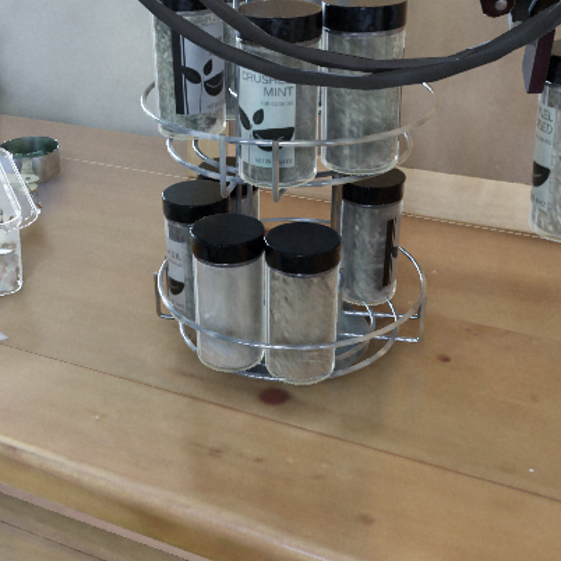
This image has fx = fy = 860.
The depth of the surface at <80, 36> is 0.957 meters.
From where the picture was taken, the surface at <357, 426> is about 0.519 meters away.
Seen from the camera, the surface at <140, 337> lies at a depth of 0.600 meters.
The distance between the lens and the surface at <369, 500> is 0.465 meters.
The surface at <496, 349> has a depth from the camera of 0.590 meters.
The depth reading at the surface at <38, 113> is 1.033 meters.
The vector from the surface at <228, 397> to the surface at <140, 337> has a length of 0.094 meters.
